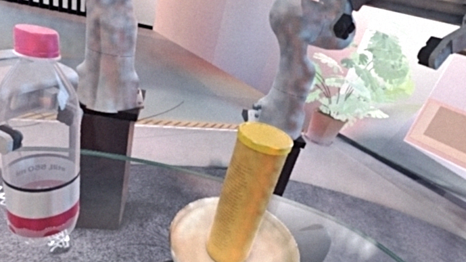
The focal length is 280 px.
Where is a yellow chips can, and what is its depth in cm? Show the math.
Position in the image: (241, 226)
Endpoints: (215, 261), (269, 125)
Span in the image = √((269 − 215)² + (261 − 125)²) = 146 px
Real span ≈ 20.9 cm
Depth = focal length × real span ÷ span in the image = 280 × 20.9 ÷ 146 = 40.1 cm
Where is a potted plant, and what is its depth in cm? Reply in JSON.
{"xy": [343, 109], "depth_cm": 196.6}
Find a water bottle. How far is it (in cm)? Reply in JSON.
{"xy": [36, 217], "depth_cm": 27.7}
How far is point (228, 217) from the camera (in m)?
0.372
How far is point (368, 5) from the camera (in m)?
0.286
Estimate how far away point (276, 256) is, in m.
0.448
